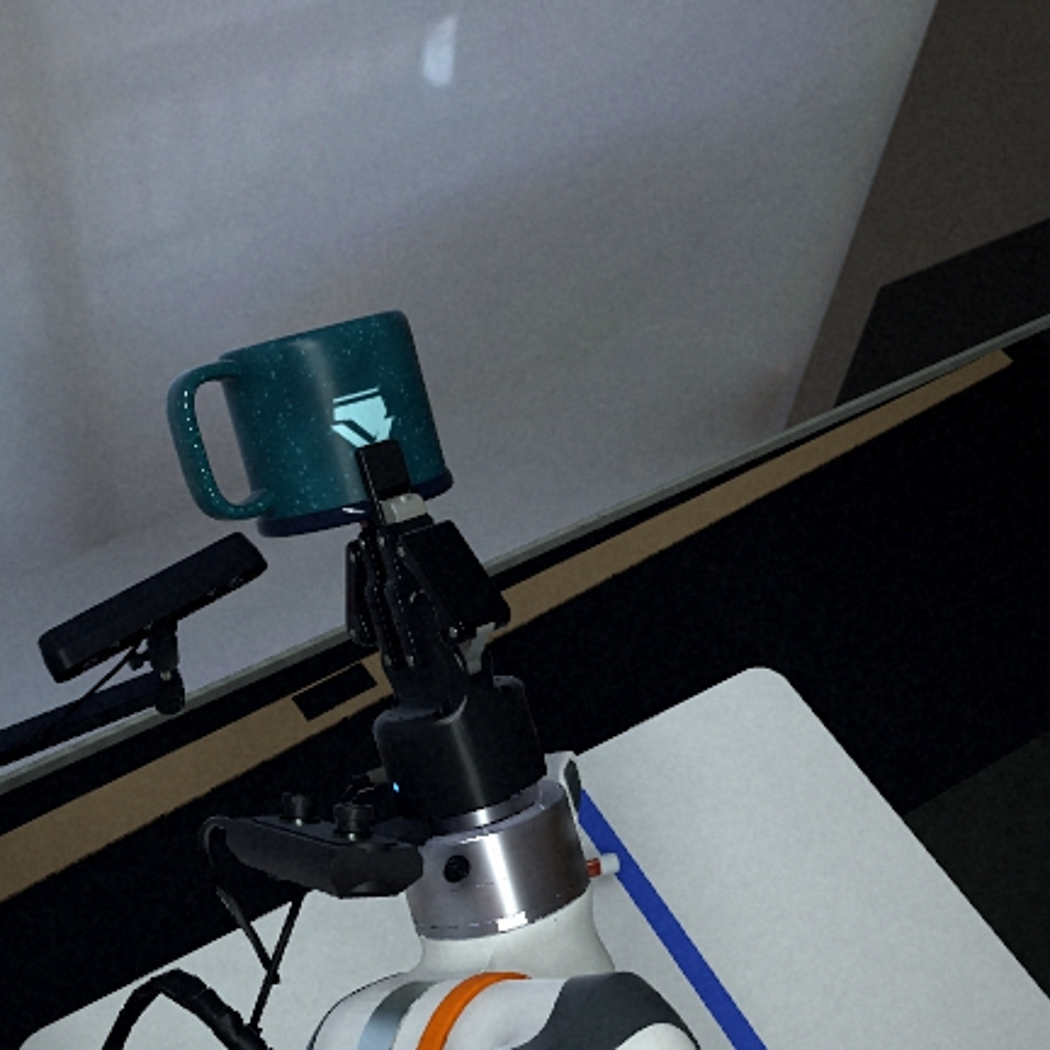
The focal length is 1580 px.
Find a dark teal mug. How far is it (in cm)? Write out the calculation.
Pixel: (375, 385)
Edges: (180, 464), (429, 402)
Span in pixels = √((429 - 180)² + (464 - 402)²) = 257 px
True span ≈ 12.3 cm
Depth = focal length × true span / span in pixels = 1580 × 12.3 / 257 = 75.6 cm
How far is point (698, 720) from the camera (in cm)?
143.9
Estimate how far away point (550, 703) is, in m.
2.309
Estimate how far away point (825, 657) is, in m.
2.408
